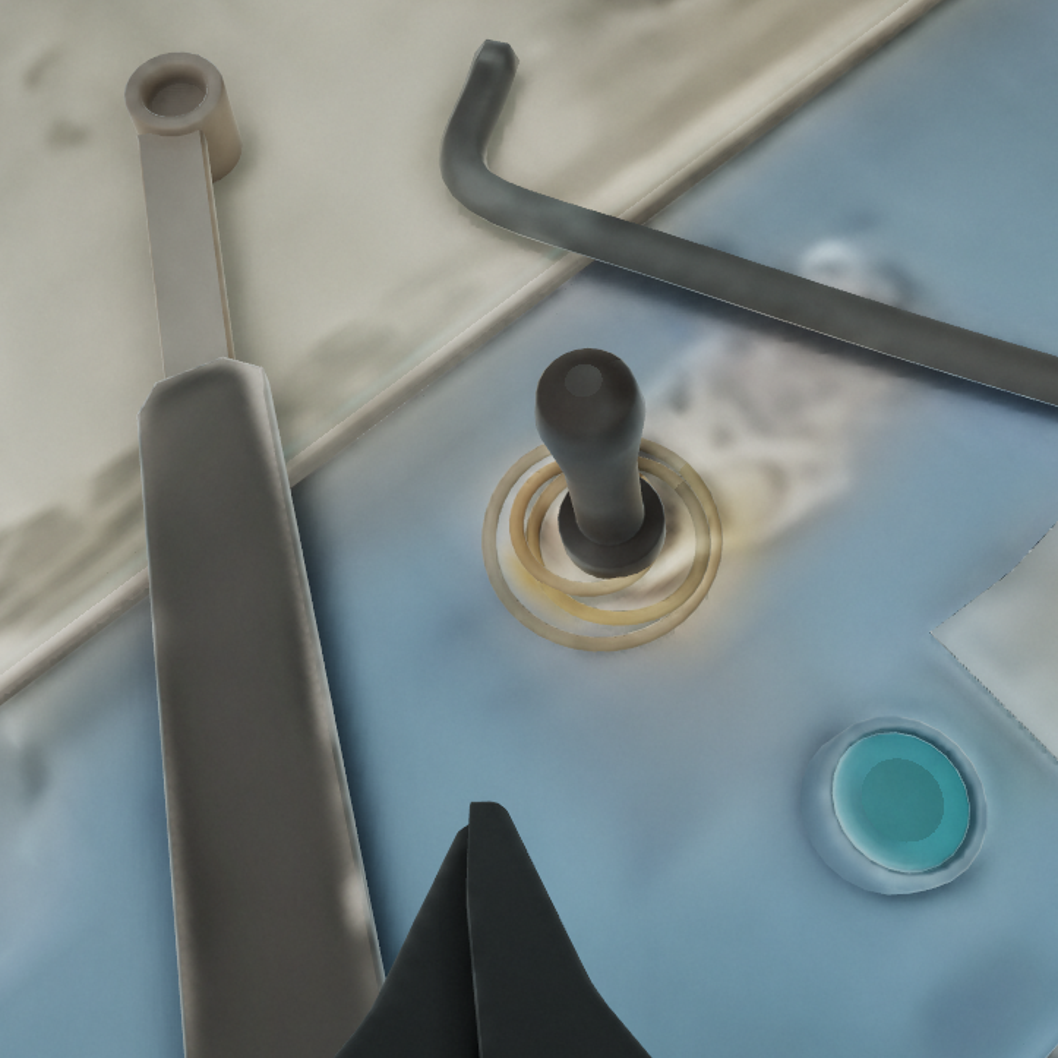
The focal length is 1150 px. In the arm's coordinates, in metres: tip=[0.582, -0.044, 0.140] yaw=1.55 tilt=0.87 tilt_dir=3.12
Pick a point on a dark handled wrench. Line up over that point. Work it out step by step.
Dark handled wrench: at (218, 648)
Where the gripper would land: (483, 914)
Offset right in the image ~ -0.047 m
Offset up in the image ~ 0.042 m
Image right, in the arm's axes = (cos(yaw), sin(yaw)) = (cos(1.55), sin(1.55)) = (0.021, 1.000)
Image up, in the arm's axes = (-sin(yaw), cos(yaw)) = (-1.000, 0.021)
Move = offset right * image right + offset up * image up = -0.047 * (0.021, 1.000) + 0.042 * (-1.000, 0.021) = (-0.043, -0.046) m
Goal = tip + move = (0.582, -0.044) + (-0.043, -0.046) = (0.539, -0.090) m
Length of the move = sqrt((-0.043)**2 + (-0.046)**2) = 0.063 m
Lined up to begin with (within 0.02 m)? 0.063 >= 0.02, so no
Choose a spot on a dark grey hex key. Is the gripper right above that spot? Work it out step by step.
Dark grey hex key: at (492, 196)
Where the gripper would land: (483, 914)
Offset right in the image ~ 0.000 m
Offset up in the image ~ 0.141 m
Image right, in the arm's axes = (cos(yaw), sin(yaw)) = (cos(1.55), sin(1.55)) = (0.021, 1.000)
Image up, in the arm's axes = (-sin(yaw), cos(yaw)) = (-1.000, 0.021)
Move = offset right * image right + offset up * image up = 0.000 * (0.021, 1.000) + 0.141 * (-1.000, 0.021) = (-0.141, 0.003) m
Goal = tip + move = (0.582, -0.044) + (-0.141, 0.003) = (0.441, -0.041) m
Length of the move = sqrt((-0.141)**2 + 0.003**2) = 0.141 m
Lined up (within 0.02 m)? 0.141 >= 0.02, so no
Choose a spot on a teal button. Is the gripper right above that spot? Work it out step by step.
Teal button: at (881, 788)
Where the gripper would land: (483, 914)
Offset right in the image ~ 0.068 m
Offset up in the image ~ 0.020 m
Image right, in the arm's axes = (cos(yaw), sin(yaw)) = (cos(1.55), sin(1.55)) = (0.021, 1.000)
Image up, in the arm's axes = (-sin(yaw), cos(yaw)) = (-1.000, 0.021)
Move = offset right * image right + offset up * image up = 0.068 * (0.021, 1.000) + 0.020 * (-1.000, 0.021) = (-0.019, 0.068) m
Goal = tip + move = (0.582, -0.044) + (-0.019, 0.068) = (0.563, 0.024) m
Length of the move = sqrt((-0.019)**2 + 0.068**2) = 0.071 m
Lined up (within 0.02 m)? 0.071 >= 0.02, so no
